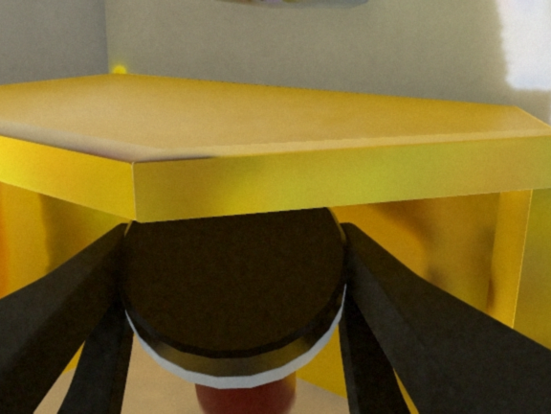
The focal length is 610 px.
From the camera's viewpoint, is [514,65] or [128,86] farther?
[128,86]

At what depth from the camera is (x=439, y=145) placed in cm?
7.3

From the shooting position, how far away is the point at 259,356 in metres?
0.102

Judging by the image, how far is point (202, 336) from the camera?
4.01 inches

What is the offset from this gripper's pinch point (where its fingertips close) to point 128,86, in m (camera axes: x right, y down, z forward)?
(-0.033, -0.042, 0.037)

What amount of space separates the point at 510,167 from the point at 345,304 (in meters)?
0.052

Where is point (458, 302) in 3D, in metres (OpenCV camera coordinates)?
(0.025, 0.013, 0.085)

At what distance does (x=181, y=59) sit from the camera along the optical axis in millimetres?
189

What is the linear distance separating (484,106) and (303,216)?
4.8cm

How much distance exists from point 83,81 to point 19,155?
0.363 ft

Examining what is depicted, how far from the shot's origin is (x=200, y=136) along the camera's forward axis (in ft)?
0.333

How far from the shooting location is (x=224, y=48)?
178 mm

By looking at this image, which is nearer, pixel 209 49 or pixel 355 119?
pixel 355 119

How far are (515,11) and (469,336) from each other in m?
0.084

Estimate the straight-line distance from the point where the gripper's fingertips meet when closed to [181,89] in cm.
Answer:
5.3

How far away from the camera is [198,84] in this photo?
17.2 centimetres

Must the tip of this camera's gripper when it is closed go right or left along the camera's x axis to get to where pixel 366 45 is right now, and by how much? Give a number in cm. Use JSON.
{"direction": "right", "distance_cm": 3.1}

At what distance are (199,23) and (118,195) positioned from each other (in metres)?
0.126

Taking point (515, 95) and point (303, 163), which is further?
point (515, 95)

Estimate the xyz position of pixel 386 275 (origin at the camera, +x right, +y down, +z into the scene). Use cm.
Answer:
(1.7, 1.1, 9.6)

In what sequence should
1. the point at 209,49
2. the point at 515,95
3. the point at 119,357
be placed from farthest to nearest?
the point at 209,49
the point at 515,95
the point at 119,357

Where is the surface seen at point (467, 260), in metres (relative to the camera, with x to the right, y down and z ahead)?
(0.046, 0.013, 0.147)

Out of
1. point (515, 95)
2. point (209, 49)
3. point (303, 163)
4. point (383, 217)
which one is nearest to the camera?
point (303, 163)

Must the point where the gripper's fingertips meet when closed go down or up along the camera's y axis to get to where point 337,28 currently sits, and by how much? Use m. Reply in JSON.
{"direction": "up", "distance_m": 0.054}

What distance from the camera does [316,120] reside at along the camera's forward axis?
0.117 meters

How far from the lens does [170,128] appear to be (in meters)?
0.108

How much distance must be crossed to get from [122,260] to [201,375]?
2.6cm
